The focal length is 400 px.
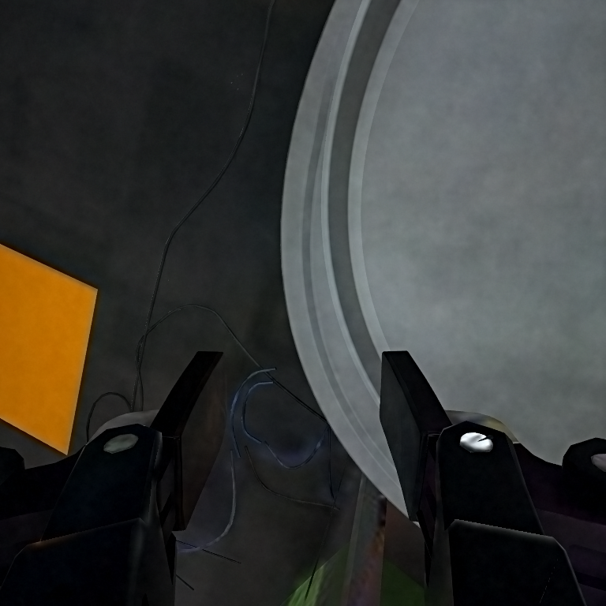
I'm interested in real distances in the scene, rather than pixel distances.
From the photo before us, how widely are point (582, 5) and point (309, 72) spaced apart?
0.301 ft

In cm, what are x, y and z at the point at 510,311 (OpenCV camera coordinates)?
(8.3, 0.3, 15.9)

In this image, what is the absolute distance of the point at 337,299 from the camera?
168 mm

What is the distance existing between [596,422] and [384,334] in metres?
0.091

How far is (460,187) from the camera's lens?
153 mm

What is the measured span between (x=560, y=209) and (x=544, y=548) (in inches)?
5.53

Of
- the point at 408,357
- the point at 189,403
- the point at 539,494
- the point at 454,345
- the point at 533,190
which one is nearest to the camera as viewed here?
the point at 539,494

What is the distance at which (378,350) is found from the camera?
0.580 feet

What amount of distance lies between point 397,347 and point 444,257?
0.142ft

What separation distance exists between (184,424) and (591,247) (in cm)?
15.4

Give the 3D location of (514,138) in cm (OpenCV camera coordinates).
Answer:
(7.7, -6.0, 14.4)

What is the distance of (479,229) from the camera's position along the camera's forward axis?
0.154 m

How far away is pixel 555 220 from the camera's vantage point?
14.7 cm

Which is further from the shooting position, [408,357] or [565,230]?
[565,230]

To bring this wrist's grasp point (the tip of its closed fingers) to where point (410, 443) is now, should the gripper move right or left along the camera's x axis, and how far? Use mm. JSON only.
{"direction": "right", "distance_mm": 22}

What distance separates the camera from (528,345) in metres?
0.160

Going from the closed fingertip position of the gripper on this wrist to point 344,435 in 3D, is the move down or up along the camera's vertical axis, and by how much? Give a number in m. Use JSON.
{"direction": "down", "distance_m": 0.040}

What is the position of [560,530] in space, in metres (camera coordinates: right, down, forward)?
(0.037, 0.033, 0.057)

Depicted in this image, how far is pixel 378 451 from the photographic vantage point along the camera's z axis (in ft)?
0.592

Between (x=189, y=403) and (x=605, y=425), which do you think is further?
(x=605, y=425)

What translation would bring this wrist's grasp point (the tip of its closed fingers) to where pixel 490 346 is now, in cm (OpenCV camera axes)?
(7.8, -0.3, 5.2)

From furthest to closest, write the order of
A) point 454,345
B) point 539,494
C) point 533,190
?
point 454,345 > point 533,190 > point 539,494

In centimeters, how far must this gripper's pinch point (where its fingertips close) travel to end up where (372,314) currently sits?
7.1

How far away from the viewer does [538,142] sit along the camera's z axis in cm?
14.3

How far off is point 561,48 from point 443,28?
0.040 m

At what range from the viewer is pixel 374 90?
15.2 centimetres
